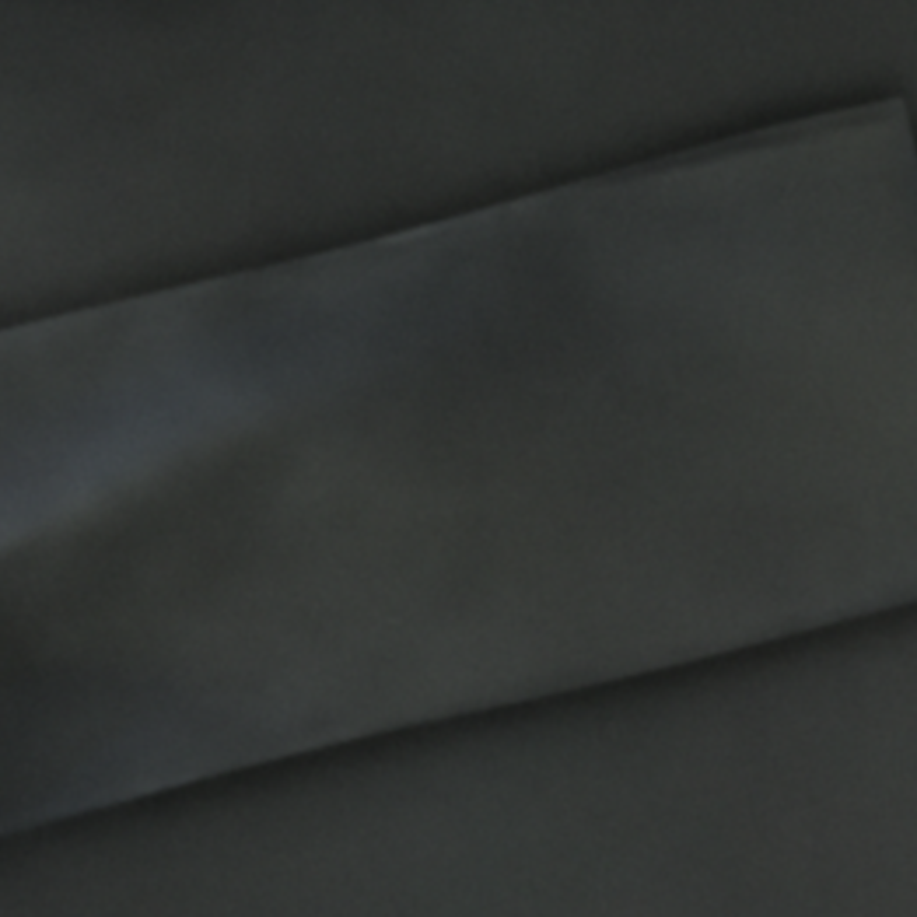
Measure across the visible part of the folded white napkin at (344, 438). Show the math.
True size ≈ 8.0 cm
Edge pixels: (297, 259), (419, 724)
Apparent size = sqrt((419 - 297)^2 + (724 - 259)^2) = 481 px
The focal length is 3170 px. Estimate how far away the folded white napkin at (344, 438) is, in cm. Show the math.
Distance from the camera = focal length * true size / apparent size = 3170 * 8.0 / 481 = 52.7 cm
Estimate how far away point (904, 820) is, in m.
0.531
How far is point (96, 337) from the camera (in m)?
0.517
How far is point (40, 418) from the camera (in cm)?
51.2
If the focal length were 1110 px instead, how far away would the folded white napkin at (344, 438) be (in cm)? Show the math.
Distance from the camera = focal length * true size / apparent size = 1110 * 8.0 / 481 = 18.5 cm
